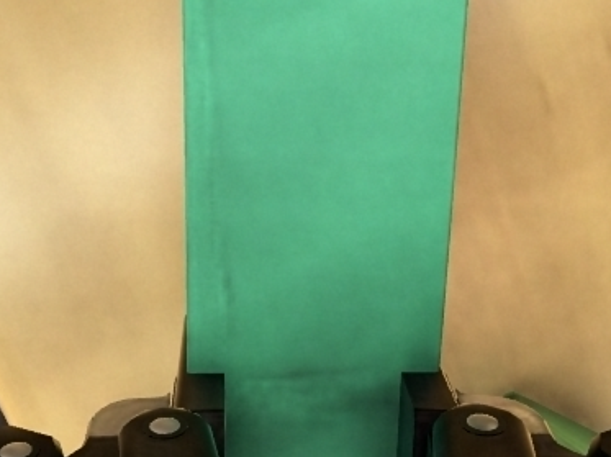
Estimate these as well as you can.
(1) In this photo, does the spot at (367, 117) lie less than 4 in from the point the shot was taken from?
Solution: Nope
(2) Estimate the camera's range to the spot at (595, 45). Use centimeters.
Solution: 23.3 cm
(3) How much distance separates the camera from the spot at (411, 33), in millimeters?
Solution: 145 mm
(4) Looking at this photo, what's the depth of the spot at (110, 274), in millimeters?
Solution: 241 mm
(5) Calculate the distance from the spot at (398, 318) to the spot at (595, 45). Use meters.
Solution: 0.101 m
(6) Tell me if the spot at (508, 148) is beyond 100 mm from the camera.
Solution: Yep
